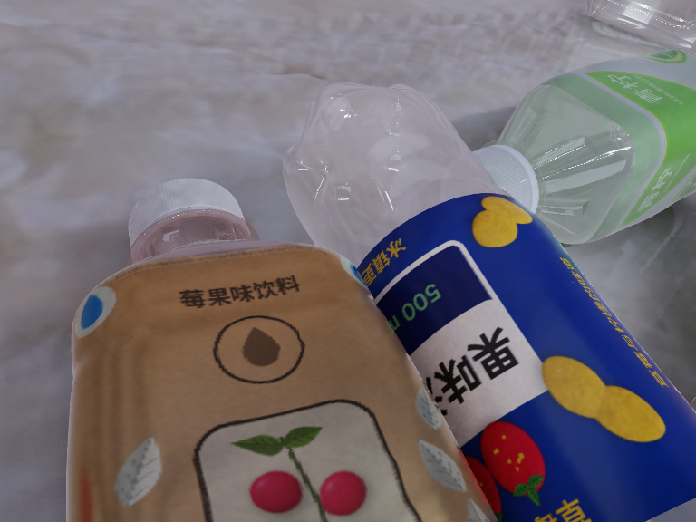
* **distance from camera to the surface at (162, 372):** 0.092 m
* **the surface at (12, 207) depth:** 0.193 m
* **the surface at (53, 187) z-depth:** 0.203 m
* **estimated depth of the surface at (366, 323):** 0.107 m
